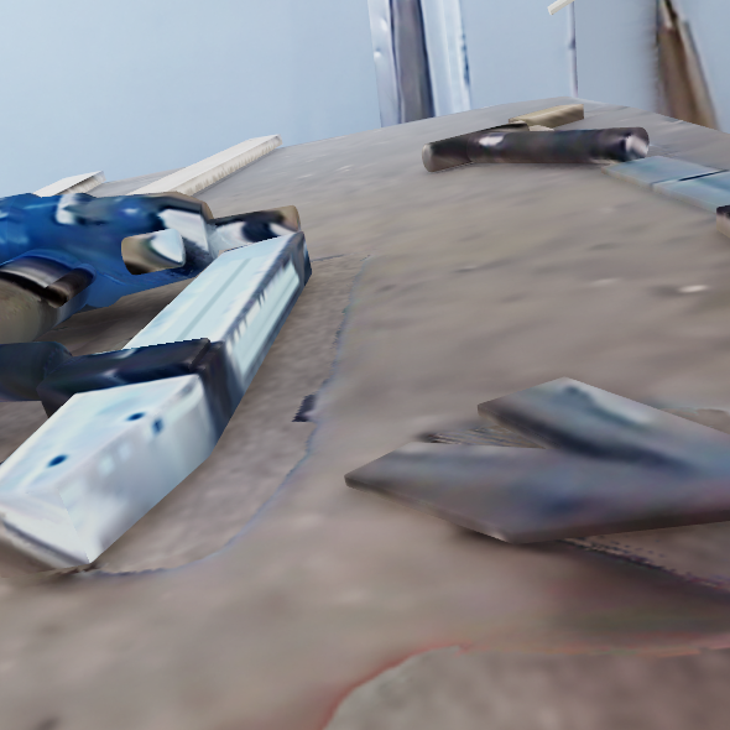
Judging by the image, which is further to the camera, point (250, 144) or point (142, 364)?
point (250, 144)

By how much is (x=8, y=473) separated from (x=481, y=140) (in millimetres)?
637

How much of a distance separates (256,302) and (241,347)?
37 mm

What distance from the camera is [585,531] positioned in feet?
0.63

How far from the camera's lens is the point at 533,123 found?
0.88 meters

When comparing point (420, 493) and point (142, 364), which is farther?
point (142, 364)

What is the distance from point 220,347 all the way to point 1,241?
232mm

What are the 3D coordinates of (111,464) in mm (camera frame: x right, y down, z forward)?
(-85, 33, 224)

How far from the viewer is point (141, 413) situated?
24.1 cm

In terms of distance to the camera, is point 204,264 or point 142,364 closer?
point 142,364

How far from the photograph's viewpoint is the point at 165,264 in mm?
414

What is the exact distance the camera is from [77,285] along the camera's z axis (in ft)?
1.36

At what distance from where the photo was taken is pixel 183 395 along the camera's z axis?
25.3cm

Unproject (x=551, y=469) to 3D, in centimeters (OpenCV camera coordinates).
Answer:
(6.0, 3.4, 21.7)

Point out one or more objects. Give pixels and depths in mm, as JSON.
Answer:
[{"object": "hammer", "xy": [511, 135], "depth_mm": 705}, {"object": "dark grey strips", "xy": [662, 465], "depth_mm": 208}, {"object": "blue pneumatic gun", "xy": [204, 343], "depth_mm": 285}]

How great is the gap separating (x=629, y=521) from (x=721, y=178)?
400mm

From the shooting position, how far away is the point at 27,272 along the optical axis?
1.304ft

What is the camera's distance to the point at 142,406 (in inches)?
9.70
